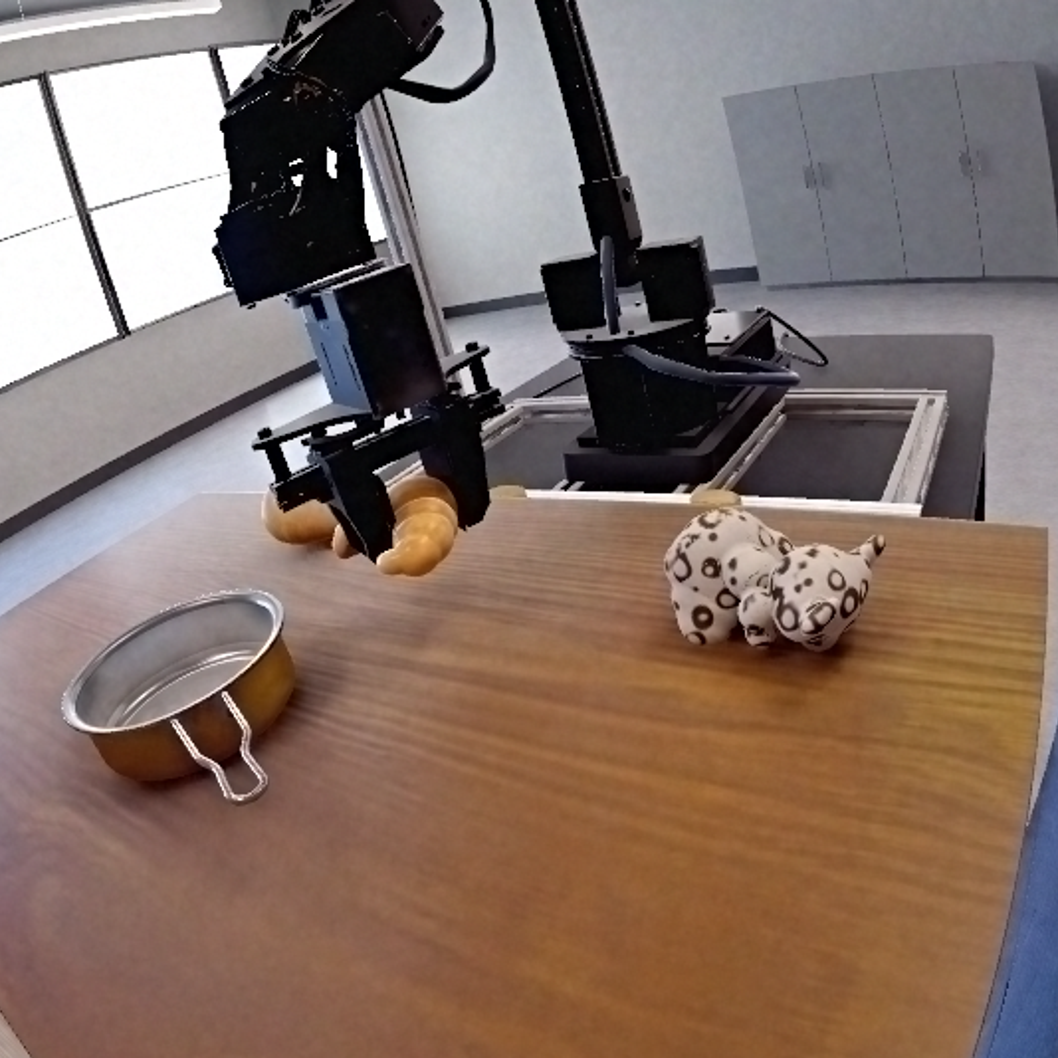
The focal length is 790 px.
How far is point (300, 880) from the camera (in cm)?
21.3
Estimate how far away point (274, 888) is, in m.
0.212
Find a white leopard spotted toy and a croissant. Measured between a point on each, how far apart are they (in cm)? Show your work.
White leopard spotted toy: at (809, 605), depth ≈ 21.7 cm
Croissant: at (423, 516), depth ≈ 29.2 cm
Offset across the image ≈ 12.1 cm
Depth offset = 29.2 - 21.7 = 7.5 cm
Total distance = sqrt(offset across the image^2 + depth offset^2) = sqrt(12.1^2 + 7.5^2) = 14.2 cm
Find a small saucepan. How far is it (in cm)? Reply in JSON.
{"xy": [183, 710], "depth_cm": 25.5}
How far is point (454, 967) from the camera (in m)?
0.173
